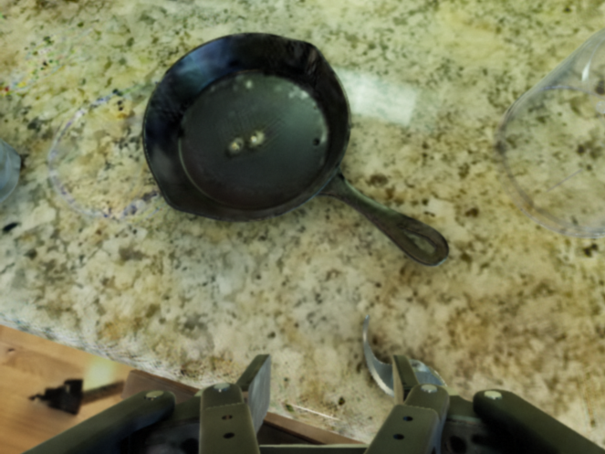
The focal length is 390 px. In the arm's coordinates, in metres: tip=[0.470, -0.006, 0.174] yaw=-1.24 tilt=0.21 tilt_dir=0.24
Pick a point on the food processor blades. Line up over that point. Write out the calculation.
Food processor blades: pixel (381, 372)
Spot straight below the gripper: (336, 353)
Gap right in the image ~ 0.031 m
Gap up in the image ~ -0.012 m
Image right, in the arm's axes = (cos(yaw), sin(yaw)) = (cos(-1.24), sin(-1.24)) = (0.325, -0.946)
Image up, in the arm's axes = (-sin(yaw), cos(yaw)) = (0.946, 0.325)
Move = gap right * image right + gap up * image up = 0.031 * (0.325, -0.946) + (-0.012) * (0.946, 0.325) = (-0.001, -0.033) m
Target = tip + move = (0.470, -0.006) + (-0.001, -0.033) = (0.469, -0.039) m
Length of the move = sqrt((-0.001)**2 + (-0.033)**2) = 0.033 m
Lined up to begin with (within 0.02 m)? 0.033 >= 0.02, so no
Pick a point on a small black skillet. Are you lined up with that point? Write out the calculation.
Small black skillet: pixel (210, 149)
Spot straight below the gripper: (336, 353)
Gap right in the image ~ -0.104 m
Gap up in the image ~ 0.156 m
Image right, in the arm's axes = (cos(yaw), sin(yaw)) = (cos(-1.24), sin(-1.24)) = (0.325, -0.946)
Image up, in the arm's axes = (-sin(yaw), cos(yaw)) = (0.946, 0.325)
Move = gap right * image right + gap up * image up = -0.104 * (0.325, -0.946) + 0.156 * (0.946, 0.325) = (0.114, 0.149) m
Target = tip + move = (0.470, -0.006) + (0.114, 0.149) = (0.584, 0.143) m
Length of the move = sqrt(0.114**2 + 0.149**2) = 0.188 m
Lined up (within 0.02 m)? 0.188 >= 0.02, so no
